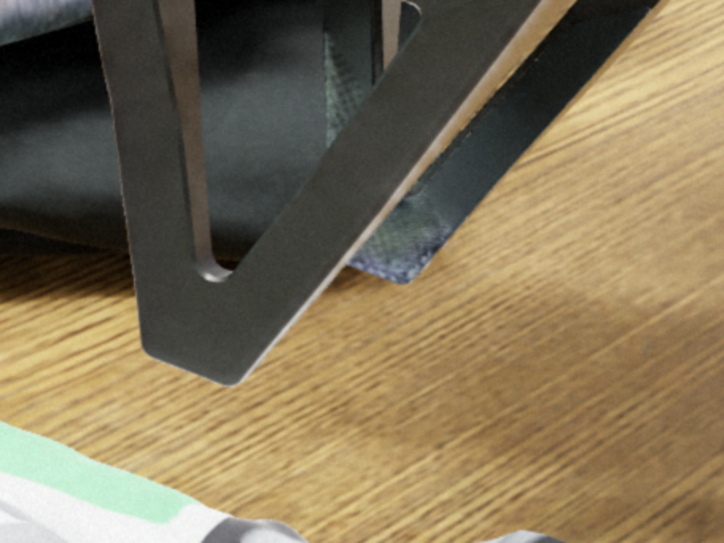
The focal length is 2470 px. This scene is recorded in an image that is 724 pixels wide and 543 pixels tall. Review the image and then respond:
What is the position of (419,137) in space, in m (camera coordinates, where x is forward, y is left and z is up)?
(0.299, -0.007, 0.016)

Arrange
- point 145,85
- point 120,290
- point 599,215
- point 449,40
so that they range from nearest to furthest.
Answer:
1. point 449,40
2. point 145,85
3. point 120,290
4. point 599,215

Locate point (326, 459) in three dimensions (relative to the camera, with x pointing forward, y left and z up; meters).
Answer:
(0.456, 0.006, -0.035)

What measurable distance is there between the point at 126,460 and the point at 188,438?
13 mm

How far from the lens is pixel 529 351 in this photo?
0.487 metres

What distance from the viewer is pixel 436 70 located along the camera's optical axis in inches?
11.57

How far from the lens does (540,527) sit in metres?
0.444

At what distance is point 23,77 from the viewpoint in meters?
0.488

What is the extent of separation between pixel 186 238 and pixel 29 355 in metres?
0.164

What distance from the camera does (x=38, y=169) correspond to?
475 millimetres

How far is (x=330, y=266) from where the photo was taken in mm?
313

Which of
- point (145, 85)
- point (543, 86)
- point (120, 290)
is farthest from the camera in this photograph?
point (120, 290)

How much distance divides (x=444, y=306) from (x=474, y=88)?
206 mm

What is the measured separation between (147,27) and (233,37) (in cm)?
20.4

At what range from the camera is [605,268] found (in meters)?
0.513

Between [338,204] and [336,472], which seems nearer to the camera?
[338,204]

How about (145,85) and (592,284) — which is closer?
(145,85)

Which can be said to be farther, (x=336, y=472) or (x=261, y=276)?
(x=336, y=472)

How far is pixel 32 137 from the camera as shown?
477 millimetres

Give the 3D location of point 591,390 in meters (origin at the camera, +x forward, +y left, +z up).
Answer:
(0.478, -0.044, -0.023)

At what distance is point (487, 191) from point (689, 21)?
0.228 metres

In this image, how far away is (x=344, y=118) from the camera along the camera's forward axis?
39.4 centimetres

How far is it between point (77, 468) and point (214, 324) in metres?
0.083
